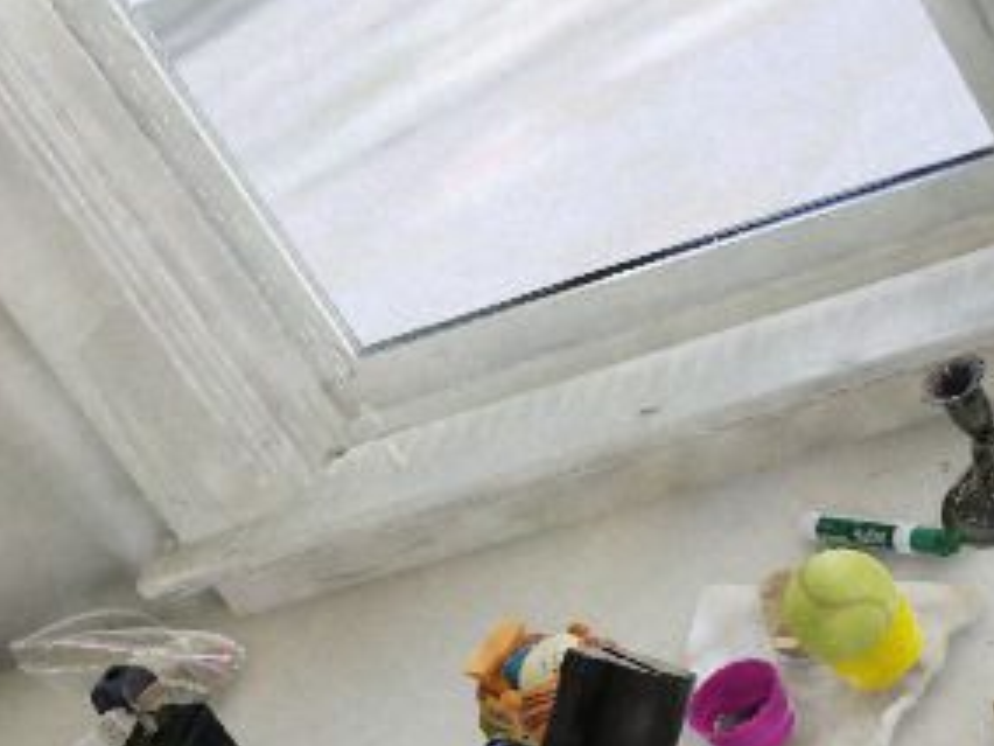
Input: Do you know how wide the green tennis ball is? Give it in meters.
Output: 0.06
Input: please estimate depth for the black clamp
Give it in meters.
Output: 2.21
